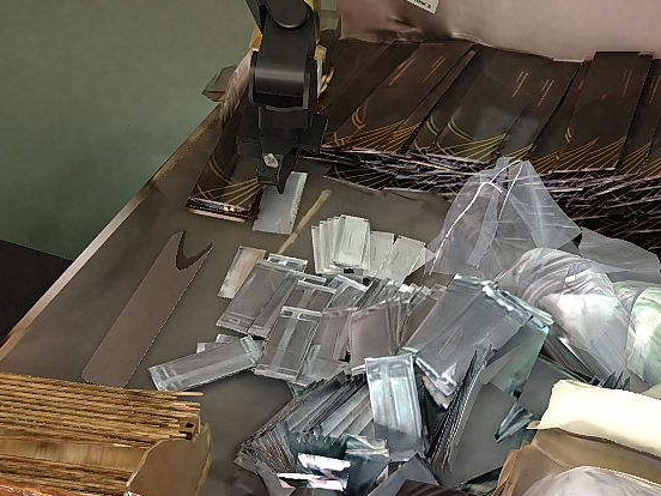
Input: How far does the camera sit from the white sachet at 353,241, in m? Answer in JSON.
Output: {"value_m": 2.21}
Input: What is the direct line distance between the clear grey packet at 283,290 and the white sachet at 353,241, in m? Answer in JSON.
Output: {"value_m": 0.12}
Input: Tell me the distance from the camera to the clear grey packet at 283,290. Answer in m. Answer in JSON.
Output: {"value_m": 2.15}
Input: What's the z-distance of the dark brown sleeve at 417,68 from the camera, in m? Answer in JSON.
Output: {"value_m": 2.44}
Input: which of the spot at pixel 402,138 and the spot at pixel 508,473 does the camera see from farther away
Answer in JSON.
Output: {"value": "spot at pixel 402,138"}
